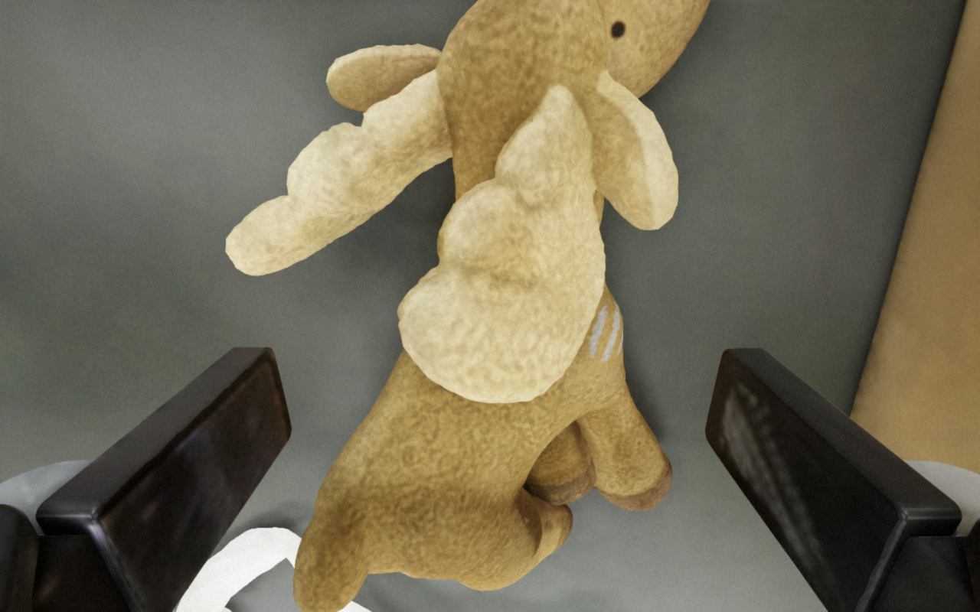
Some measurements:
- How much left-right adjustment before the fingers are lined up with the spot at [859, 225]? Round it.
- Right by 13 centimeters.
- How much left-right adjustment before the fingers are lined up with the spot at [811, 162]? Round it.
- Right by 11 centimeters.
- How much left-right adjustment before the fingers are lined up with the spot at [24, 88]? Round it.
- Left by 15 centimeters.
